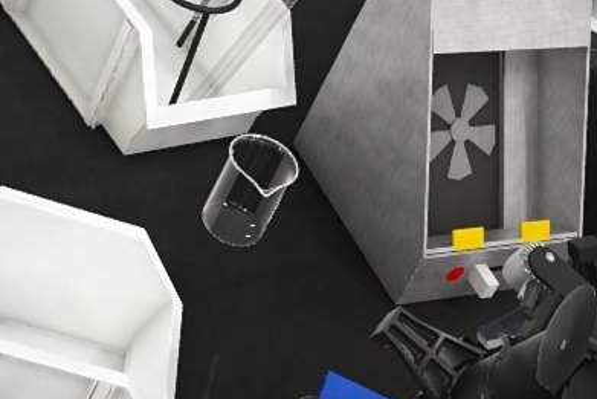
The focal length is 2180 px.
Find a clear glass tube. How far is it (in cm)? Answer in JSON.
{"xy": [237, 58], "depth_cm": 173.8}
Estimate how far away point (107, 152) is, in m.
1.714
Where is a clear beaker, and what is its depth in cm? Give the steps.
Pixel: (228, 214)
Opposite edges: (223, 241), (273, 140)
Apparent size = √((273 − 223)² + (241 − 140)²) = 113 px
True size ≈ 8.6 cm
Distance = focal length × true size ÷ apparent size = 2180 × 8.6 ÷ 113 = 165.9 cm
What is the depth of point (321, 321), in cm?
166.9
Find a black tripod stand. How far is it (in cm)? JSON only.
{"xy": [196, 42], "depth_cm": 170.0}
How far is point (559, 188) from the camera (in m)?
1.800
